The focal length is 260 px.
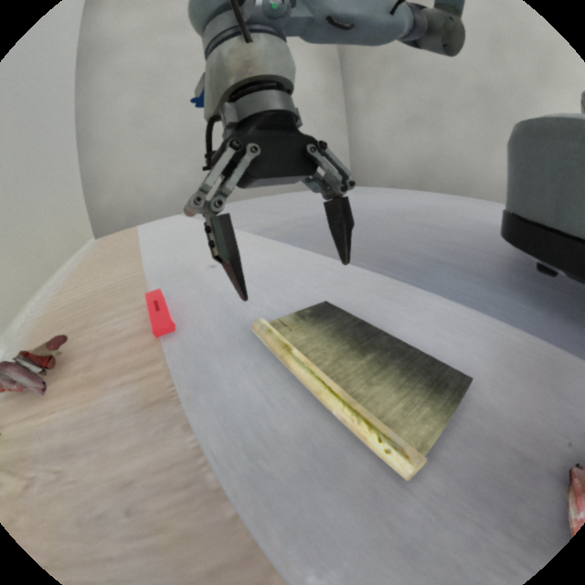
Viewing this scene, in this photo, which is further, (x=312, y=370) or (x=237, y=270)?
(x=312, y=370)

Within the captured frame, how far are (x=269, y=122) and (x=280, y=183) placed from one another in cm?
5.1

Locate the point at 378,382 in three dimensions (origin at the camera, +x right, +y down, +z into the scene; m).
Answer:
(0.064, 0.067, 0.175)

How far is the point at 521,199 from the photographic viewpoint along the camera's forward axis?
0.240 meters

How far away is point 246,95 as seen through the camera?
0.145 meters

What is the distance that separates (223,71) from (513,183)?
39.7cm

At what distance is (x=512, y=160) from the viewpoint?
9.66 inches

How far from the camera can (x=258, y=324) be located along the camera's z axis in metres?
0.252

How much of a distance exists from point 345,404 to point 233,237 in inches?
5.12

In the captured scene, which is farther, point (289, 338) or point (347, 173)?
point (289, 338)

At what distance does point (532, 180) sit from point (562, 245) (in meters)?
0.094

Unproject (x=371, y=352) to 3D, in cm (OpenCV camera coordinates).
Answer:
(6.7, 5.1, 20.6)

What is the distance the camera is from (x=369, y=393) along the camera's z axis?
168 millimetres

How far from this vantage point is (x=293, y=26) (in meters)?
0.162

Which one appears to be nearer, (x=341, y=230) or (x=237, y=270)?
(x=237, y=270)

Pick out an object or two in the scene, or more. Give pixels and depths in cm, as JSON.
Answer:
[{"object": "red utility knife", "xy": [157, 319], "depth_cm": 27.3}, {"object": "wide scraper", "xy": [397, 402], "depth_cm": 15.6}]

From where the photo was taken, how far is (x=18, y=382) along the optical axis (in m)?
0.154

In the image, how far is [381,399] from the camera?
0.160 m
